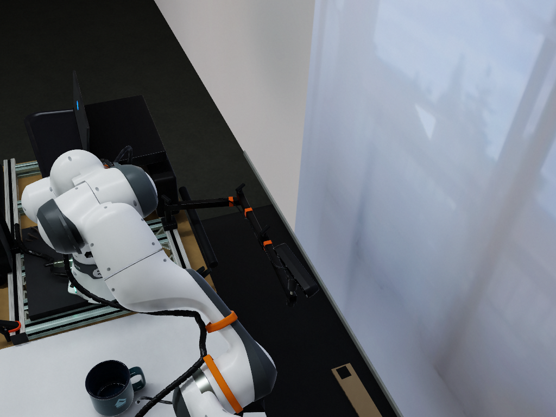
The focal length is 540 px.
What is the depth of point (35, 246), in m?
1.597
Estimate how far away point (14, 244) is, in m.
1.600
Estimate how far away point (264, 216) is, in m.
2.926
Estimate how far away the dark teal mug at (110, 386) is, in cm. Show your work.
Real span ≈ 11.9 cm
Edges: (94, 408), (126, 366)
Span in pixels = √((126 − 94)² + (408 − 366)²) = 53 px
Distance = focal length × real span / span in pixels = 540 × 11.9 / 53 = 121.2 cm
